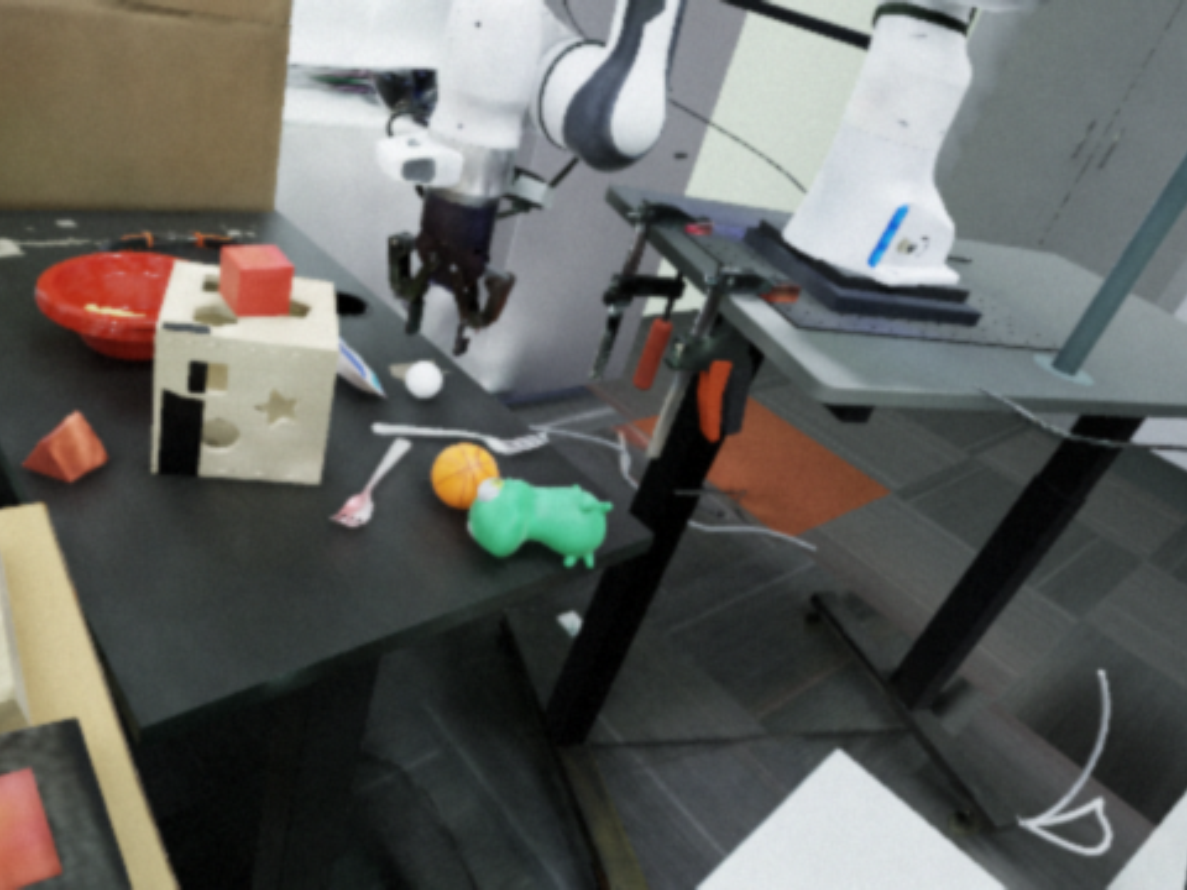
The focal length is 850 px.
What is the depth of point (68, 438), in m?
0.702
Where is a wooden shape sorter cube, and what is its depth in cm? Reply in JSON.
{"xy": [194, 349], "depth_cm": 68.6}
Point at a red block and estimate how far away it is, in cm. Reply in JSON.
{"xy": [68, 461], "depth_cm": 70.3}
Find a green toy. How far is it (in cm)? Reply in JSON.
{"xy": [555, 522], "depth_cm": 75.6}
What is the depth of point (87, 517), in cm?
67.9
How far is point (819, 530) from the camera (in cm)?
235.6
